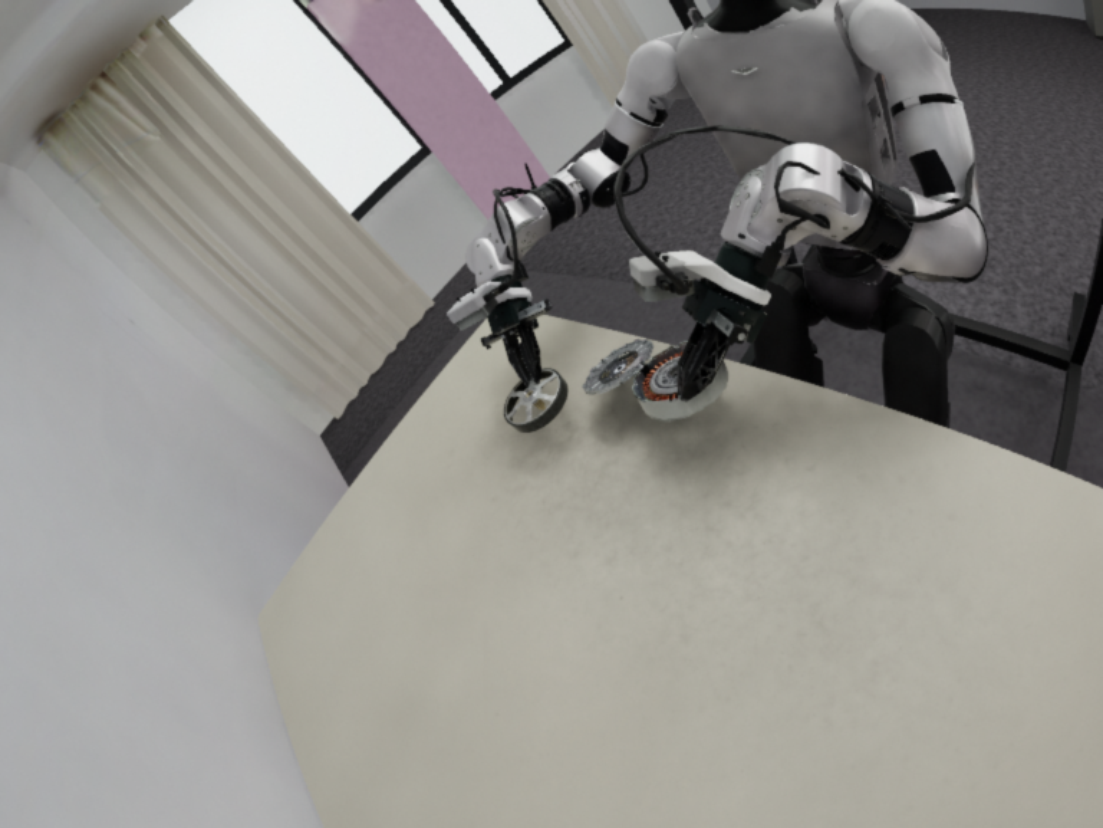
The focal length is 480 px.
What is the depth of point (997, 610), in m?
0.232
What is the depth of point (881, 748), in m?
0.231
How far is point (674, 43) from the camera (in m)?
0.418
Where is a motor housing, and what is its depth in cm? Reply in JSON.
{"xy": [649, 391], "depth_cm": 46.7}
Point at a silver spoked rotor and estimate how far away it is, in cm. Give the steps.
Position in the image: (532, 394)
Edges: (511, 426), (561, 376)
Apparent size = sqrt((561 - 511)^2 + (426 - 376)^2) = 71 px
True size ≈ 8.3 cm
Distance = focal length * true size / apparent size = 480 * 8.3 / 71 = 56.1 cm
